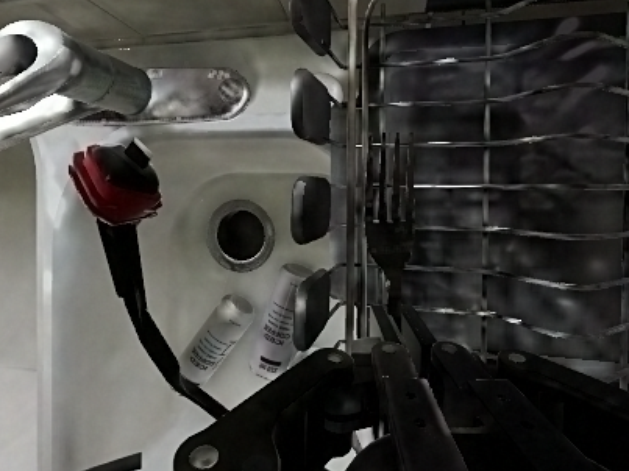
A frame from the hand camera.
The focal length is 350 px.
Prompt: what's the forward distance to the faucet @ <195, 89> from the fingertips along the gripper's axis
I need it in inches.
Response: 7.2

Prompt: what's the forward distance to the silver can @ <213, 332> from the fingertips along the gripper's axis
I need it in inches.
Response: 13.0

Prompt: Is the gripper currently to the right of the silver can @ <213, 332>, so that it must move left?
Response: yes

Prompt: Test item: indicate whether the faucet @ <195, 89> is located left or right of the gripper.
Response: left

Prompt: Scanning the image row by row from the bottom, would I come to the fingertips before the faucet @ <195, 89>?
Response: yes

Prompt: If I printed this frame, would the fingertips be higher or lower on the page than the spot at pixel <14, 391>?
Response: higher

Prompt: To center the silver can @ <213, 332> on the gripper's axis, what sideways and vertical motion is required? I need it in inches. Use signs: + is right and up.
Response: -6.9, -6.5

